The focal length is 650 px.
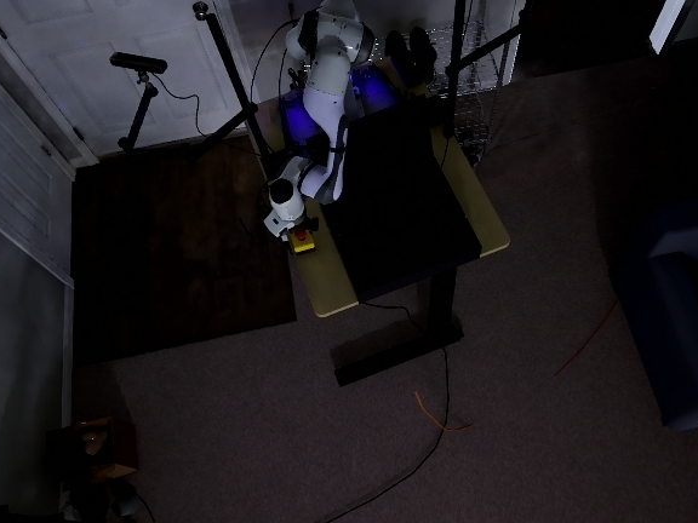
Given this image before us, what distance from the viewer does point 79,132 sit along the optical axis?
3.490 meters

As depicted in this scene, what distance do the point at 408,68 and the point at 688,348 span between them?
4.903 ft

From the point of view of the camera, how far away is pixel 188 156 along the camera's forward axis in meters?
1.943

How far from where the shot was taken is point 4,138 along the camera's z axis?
9.914ft

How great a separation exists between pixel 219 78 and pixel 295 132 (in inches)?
44.48

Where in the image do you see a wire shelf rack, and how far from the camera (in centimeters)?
(496, 97), 310.9 centimeters

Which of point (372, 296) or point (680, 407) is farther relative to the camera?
point (680, 407)

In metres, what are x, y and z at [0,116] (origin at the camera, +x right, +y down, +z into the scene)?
(-1.628, -0.676, 3.023)

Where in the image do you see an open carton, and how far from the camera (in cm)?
(99, 442), 284.7 cm

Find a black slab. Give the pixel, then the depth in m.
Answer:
(384, 141), 2.064 m

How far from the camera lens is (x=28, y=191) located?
124.45 inches

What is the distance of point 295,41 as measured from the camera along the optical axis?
2.048m

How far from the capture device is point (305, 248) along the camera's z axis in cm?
216.1

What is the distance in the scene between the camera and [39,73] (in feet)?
10.110

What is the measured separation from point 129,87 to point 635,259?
2.530 meters

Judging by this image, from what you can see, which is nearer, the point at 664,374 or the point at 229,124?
the point at 229,124

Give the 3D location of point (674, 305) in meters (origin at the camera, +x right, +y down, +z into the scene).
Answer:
(1.264, 0.172, 2.561)

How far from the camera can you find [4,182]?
9.672 feet

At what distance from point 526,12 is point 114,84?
210.4 centimetres

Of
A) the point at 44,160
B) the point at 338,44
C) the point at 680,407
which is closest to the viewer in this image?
the point at 338,44
